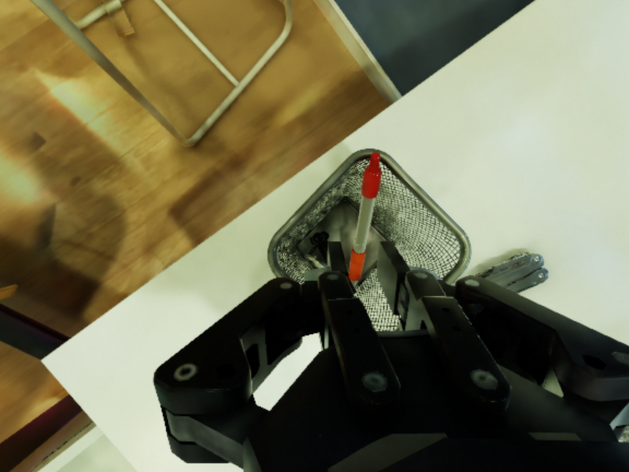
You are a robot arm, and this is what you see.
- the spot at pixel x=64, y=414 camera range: 63 centimeters.
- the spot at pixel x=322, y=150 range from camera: 103 centimeters.
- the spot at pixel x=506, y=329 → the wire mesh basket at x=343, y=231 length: 19 centimeters.
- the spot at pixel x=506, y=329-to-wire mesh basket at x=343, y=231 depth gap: 18 centimeters.
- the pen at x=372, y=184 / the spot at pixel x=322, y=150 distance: 87 centimeters.
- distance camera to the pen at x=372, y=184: 19 centimeters.
